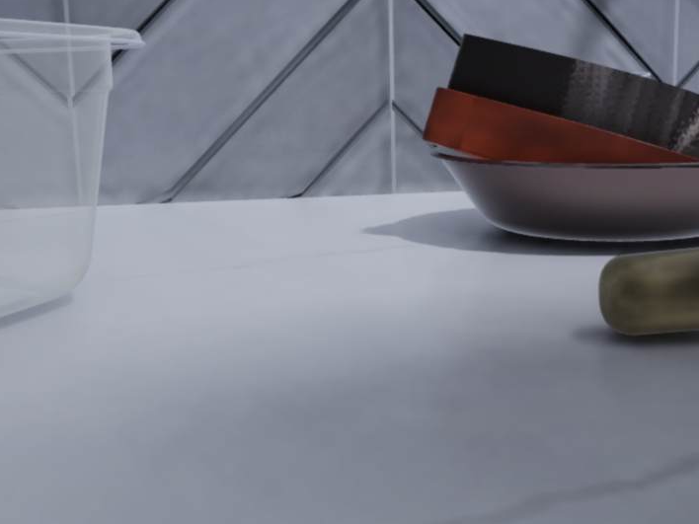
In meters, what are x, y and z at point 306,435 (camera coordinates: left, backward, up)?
(0.007, -0.161, -0.027)

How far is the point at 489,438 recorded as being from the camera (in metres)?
0.157

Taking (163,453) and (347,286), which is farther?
(347,286)

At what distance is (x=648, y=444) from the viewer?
15.2 centimetres

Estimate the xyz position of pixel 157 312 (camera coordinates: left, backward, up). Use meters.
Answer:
(0.047, -0.253, -0.012)

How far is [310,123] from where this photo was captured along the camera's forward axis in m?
0.498

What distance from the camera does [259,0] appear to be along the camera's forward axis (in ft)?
1.590

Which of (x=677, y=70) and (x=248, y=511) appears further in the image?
(x=677, y=70)

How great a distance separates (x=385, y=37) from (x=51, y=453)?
1.223ft

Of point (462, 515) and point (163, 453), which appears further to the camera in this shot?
point (163, 453)

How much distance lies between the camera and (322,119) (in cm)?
49.9

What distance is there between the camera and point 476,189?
355 mm

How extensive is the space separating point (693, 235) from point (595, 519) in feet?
0.760

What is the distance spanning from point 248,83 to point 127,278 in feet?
0.694

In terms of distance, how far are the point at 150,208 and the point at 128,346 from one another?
0.847 feet

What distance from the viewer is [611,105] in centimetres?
33.3

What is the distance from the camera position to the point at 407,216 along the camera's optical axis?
16.64 inches
